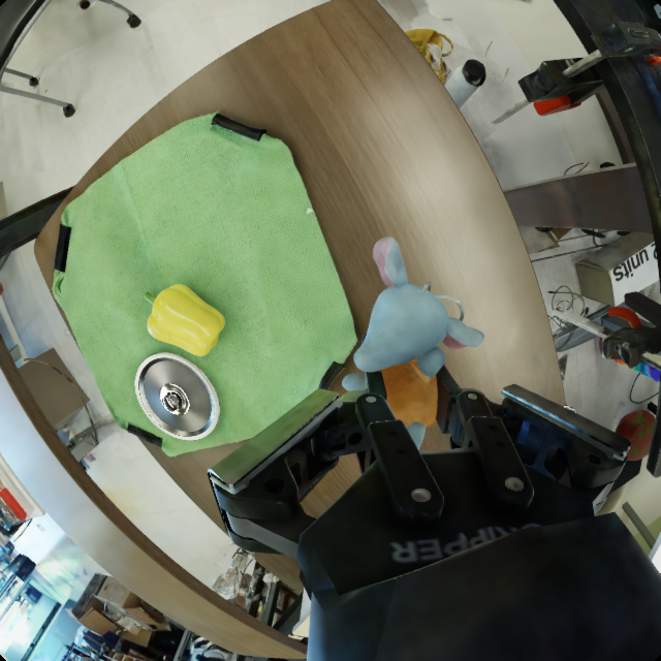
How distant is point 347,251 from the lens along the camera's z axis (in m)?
0.24

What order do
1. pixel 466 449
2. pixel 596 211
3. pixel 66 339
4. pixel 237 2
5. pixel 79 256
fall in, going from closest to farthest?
pixel 466 449, pixel 79 256, pixel 596 211, pixel 237 2, pixel 66 339

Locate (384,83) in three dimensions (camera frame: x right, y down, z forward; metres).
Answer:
(0.043, -0.195, 0.196)

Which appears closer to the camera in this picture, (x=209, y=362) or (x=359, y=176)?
(x=359, y=176)

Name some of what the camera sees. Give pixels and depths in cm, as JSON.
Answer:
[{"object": "yellow pepper", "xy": [171, 311], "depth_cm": 21.5}, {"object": "plush toy", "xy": [398, 314], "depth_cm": 13.7}, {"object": "silver pot lid", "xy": [184, 398], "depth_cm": 28.0}]

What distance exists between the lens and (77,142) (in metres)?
0.84

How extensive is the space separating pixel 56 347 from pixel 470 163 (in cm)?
169.8

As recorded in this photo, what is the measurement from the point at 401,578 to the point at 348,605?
1.1 centimetres

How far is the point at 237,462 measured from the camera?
3.12 inches

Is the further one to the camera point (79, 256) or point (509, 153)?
point (509, 153)

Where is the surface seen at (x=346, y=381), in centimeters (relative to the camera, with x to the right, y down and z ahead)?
(0.9, 2.8, 17.5)

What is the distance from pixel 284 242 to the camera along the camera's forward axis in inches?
9.33

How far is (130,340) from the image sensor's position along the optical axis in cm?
27.3

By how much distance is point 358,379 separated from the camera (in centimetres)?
17.2

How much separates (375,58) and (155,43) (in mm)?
1216

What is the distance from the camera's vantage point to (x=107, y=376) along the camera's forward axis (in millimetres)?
291

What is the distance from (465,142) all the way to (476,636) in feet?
0.90

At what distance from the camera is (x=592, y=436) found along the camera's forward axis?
0.255 feet
